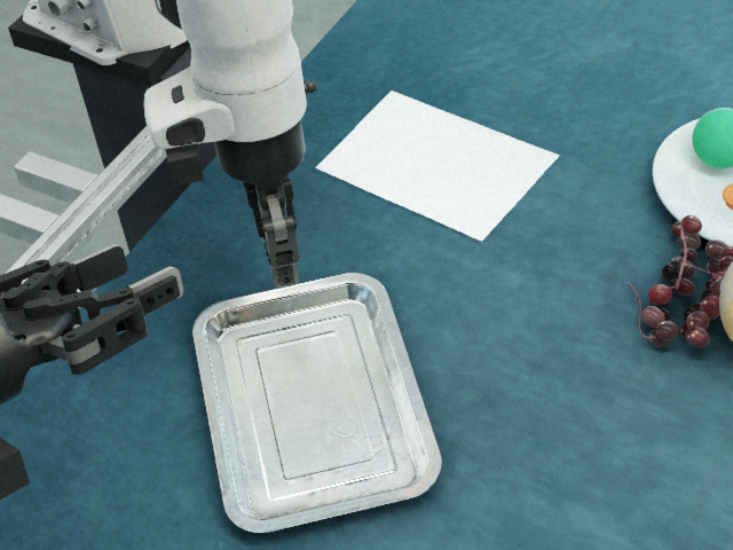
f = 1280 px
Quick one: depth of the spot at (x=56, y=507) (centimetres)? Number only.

108.2

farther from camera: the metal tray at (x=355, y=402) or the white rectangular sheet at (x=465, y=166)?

white rectangular sheet

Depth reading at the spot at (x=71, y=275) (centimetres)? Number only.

88.2

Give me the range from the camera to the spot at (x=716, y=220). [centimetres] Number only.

124.6

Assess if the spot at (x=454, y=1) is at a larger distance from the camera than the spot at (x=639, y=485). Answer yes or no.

Yes.

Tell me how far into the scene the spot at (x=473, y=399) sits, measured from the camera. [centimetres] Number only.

112.7

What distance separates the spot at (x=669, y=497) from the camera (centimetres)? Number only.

104.4

